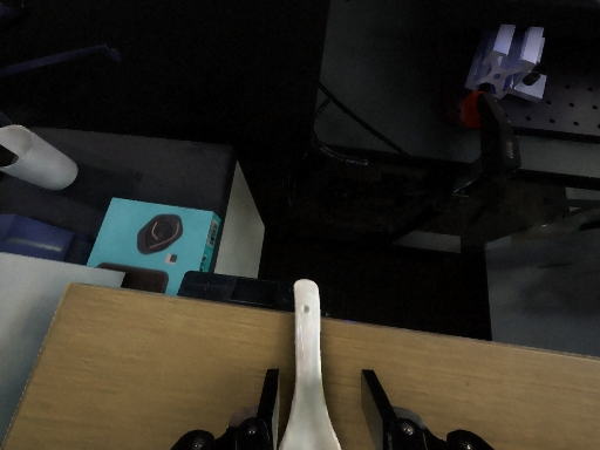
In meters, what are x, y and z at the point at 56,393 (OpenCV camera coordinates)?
(-0.151, 0.104, 0.152)

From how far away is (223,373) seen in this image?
157 mm

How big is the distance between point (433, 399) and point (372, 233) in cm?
79.2

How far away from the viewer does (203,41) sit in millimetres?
1283

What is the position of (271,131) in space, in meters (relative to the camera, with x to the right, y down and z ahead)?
(-0.132, -0.427, 1.127)

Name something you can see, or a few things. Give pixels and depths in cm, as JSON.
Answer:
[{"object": "white spoon", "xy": [314, 415], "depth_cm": 14.8}]

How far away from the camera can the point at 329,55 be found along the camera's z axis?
30.9 centimetres

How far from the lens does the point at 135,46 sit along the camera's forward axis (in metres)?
1.269

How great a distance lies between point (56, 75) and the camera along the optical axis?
1.209 meters

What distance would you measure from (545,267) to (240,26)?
168.0 centimetres

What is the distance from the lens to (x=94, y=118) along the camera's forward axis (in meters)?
1.138

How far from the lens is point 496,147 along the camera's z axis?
22.4cm

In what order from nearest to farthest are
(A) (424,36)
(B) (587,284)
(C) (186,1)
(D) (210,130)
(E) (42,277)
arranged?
(E) (42,277) < (A) (424,36) < (B) (587,284) < (D) (210,130) < (C) (186,1)

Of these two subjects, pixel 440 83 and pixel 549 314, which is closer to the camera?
pixel 440 83

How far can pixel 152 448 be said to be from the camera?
0.475 feet

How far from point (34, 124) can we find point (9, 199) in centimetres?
109.2

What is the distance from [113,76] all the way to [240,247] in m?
1.262
